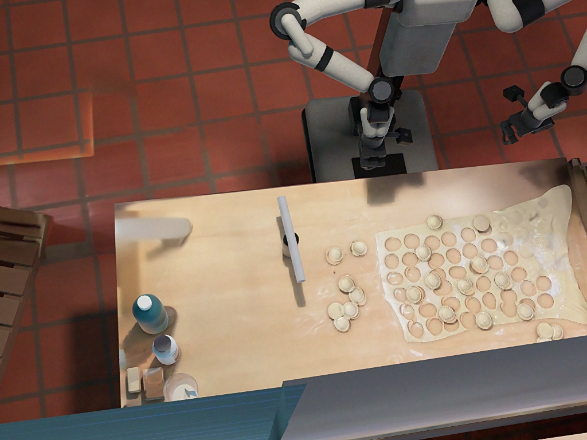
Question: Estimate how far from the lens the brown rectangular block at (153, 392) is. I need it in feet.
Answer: 5.9 ft

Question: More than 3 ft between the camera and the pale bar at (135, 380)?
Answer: yes

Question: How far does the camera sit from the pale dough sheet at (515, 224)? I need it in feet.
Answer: 6.8 ft

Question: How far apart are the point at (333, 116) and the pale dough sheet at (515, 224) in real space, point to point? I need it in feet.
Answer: 3.1 ft

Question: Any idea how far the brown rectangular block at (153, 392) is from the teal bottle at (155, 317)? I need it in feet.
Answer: 0.7 ft

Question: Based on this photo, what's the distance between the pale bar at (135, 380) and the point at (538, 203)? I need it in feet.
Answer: 4.1 ft

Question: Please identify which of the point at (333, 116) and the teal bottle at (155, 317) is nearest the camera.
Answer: the teal bottle at (155, 317)

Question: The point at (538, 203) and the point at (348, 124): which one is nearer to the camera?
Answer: the point at (538, 203)

